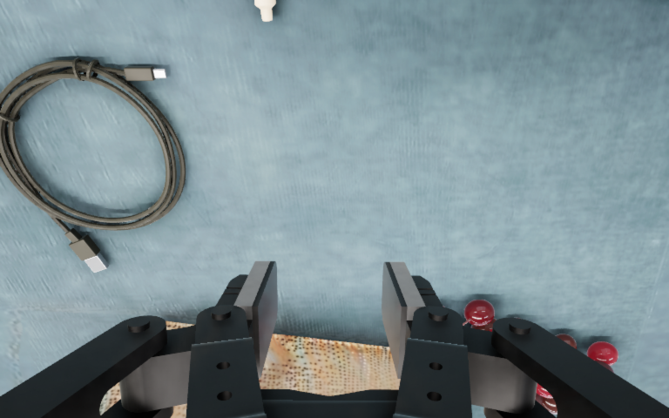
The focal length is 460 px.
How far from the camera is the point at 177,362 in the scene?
108mm

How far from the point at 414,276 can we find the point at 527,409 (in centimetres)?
5.4

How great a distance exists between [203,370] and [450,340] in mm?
54

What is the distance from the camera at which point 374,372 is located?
0.341 meters

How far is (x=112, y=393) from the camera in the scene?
29.5cm

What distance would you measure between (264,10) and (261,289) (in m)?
0.165

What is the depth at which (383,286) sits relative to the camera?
0.158m

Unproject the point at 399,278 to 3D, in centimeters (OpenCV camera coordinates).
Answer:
(2.0, 2.1, 14.1)

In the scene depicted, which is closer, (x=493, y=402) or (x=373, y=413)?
(x=373, y=413)

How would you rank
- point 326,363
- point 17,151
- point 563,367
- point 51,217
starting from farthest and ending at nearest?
point 326,363
point 51,217
point 17,151
point 563,367

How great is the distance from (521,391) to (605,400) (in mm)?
25

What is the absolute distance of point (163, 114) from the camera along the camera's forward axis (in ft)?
0.896

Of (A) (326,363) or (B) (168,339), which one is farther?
(A) (326,363)

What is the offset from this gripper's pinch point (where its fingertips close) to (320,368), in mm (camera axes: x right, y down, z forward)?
(-8, 88, 181)

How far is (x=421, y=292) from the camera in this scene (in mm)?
141

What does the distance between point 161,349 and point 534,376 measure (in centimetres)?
8.4

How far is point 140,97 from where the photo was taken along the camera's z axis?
262mm

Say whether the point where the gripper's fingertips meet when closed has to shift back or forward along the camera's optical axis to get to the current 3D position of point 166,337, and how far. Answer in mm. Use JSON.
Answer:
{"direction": "back", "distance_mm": 45}

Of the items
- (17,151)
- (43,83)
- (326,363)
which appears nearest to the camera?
(43,83)

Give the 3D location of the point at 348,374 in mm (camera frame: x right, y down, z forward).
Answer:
(11, 121, 336)

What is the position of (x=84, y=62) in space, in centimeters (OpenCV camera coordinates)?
(-14.0, -8.2, 25.6)

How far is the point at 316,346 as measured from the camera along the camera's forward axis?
356 millimetres

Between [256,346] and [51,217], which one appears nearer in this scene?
[256,346]

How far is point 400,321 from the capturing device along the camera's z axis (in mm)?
124

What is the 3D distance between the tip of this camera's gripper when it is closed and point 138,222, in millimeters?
196

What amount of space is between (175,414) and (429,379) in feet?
0.844

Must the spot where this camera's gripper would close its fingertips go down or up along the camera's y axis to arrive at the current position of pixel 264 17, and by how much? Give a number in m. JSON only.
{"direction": "up", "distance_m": 0.129}
